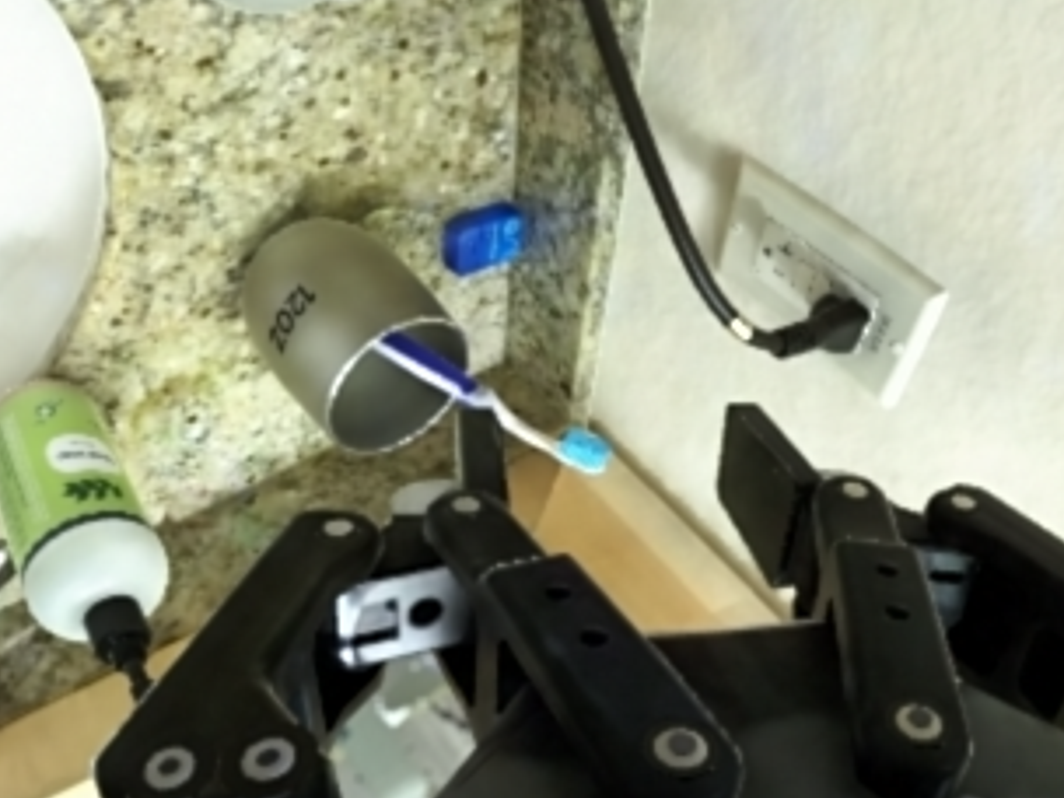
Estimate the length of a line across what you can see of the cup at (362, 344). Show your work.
Physical size ≈ 12.2 cm
Edge pixels: (267, 241), (433, 422)
Apparent size = √((433 − 267)² + (422 − 241)²) = 246 px
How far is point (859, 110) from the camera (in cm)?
29.5
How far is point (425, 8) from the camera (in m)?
0.388
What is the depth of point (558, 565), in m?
0.097
